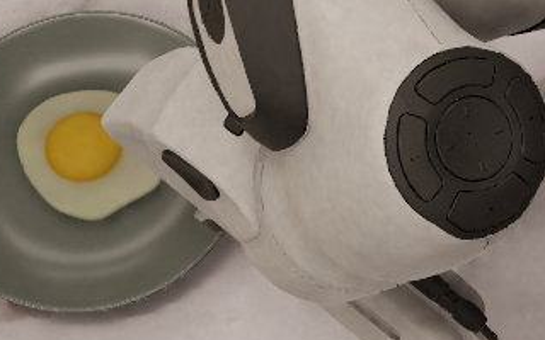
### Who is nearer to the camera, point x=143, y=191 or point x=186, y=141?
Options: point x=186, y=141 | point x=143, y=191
point x=186, y=141

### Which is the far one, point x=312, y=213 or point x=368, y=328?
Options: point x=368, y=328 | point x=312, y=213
point x=368, y=328

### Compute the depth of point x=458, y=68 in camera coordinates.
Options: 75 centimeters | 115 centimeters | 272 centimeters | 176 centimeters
75 centimeters

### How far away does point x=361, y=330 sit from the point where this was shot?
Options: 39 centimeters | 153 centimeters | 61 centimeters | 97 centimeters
97 centimeters

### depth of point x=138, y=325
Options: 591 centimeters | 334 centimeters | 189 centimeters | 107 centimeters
107 centimeters

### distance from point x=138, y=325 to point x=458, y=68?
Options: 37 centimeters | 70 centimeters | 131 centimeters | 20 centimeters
37 centimeters

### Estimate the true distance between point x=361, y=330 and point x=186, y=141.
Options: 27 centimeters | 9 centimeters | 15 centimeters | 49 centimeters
15 centimeters

